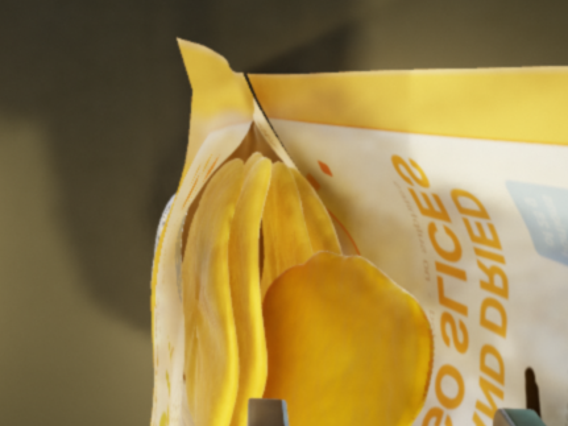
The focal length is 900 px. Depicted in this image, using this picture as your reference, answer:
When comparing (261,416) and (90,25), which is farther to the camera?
(90,25)

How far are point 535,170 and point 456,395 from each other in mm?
68

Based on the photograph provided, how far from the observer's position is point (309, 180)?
24.3 centimetres

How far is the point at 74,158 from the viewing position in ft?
0.991

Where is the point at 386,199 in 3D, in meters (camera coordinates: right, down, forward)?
(0.024, -0.003, 0.210)

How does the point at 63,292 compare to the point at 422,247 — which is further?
the point at 63,292

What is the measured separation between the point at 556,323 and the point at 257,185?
78 mm

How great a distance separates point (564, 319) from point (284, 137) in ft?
0.319

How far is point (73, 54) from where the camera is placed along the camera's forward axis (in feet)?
0.971

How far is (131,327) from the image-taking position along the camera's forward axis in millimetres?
314

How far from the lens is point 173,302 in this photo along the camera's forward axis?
0.693ft

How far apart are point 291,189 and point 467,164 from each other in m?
0.071

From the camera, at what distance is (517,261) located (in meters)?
0.176

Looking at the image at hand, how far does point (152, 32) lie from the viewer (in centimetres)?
29.6

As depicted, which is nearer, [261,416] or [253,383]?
[261,416]

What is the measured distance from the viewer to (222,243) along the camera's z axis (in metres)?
0.213

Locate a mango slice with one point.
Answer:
(208, 354)

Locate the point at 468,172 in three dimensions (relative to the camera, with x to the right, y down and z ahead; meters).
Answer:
(0.035, -0.008, 0.171)
